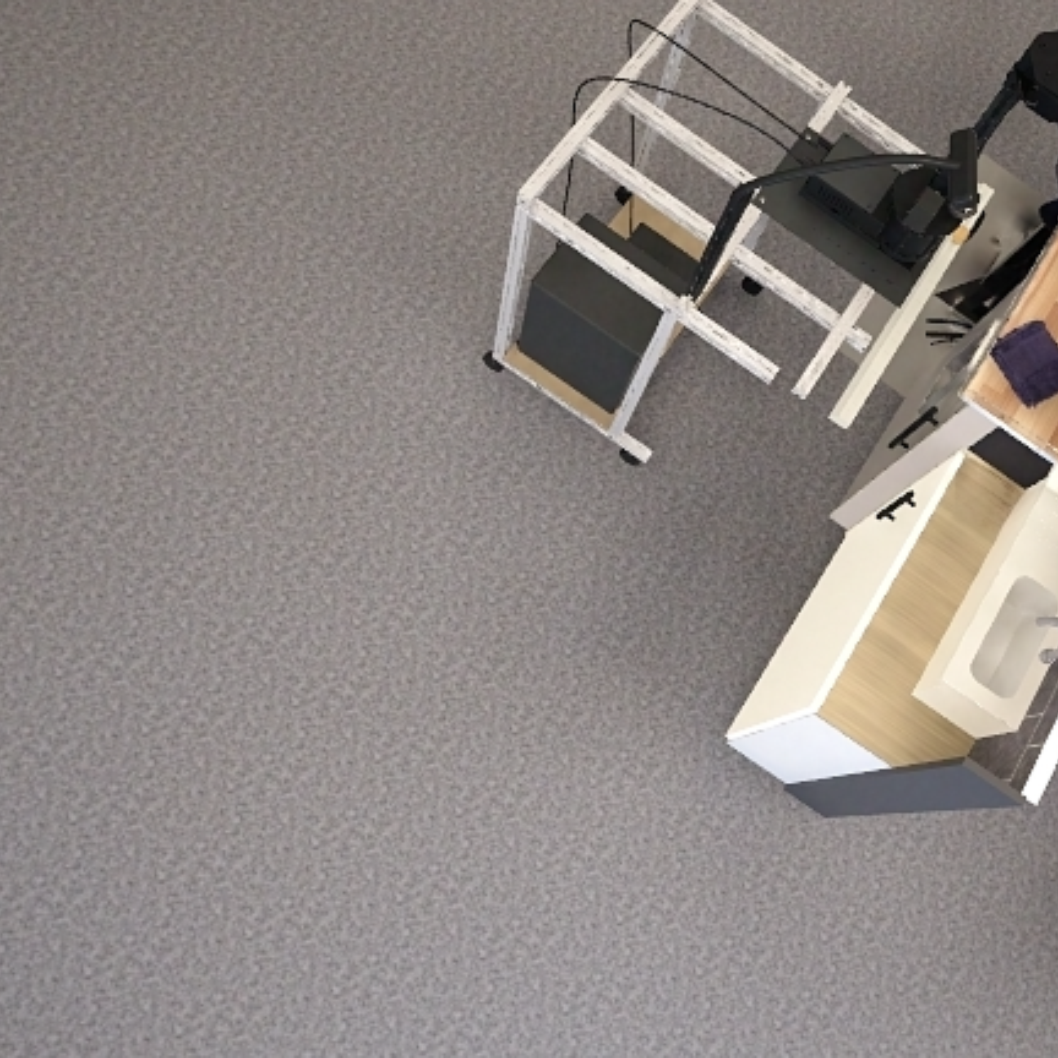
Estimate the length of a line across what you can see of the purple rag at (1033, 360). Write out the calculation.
Physical size ≈ 10.9 cm
Opposite edges: (1013, 330), (1055, 394)
Size in the image = √((1055 − 1013)² + (394 − 330)²) = 77 px
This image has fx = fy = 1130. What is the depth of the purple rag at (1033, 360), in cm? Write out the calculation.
Distance = focal length × physical size / size in the image = 1130 × 10.9 / 77 = 160.0 cm
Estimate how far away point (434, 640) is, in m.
1.921
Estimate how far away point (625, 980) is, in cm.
185.0
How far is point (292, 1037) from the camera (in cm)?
171.9
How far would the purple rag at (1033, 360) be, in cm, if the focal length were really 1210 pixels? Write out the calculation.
Distance = focal length × physical size / size in the image = 1210 × 10.9 / 77 = 171.3 cm
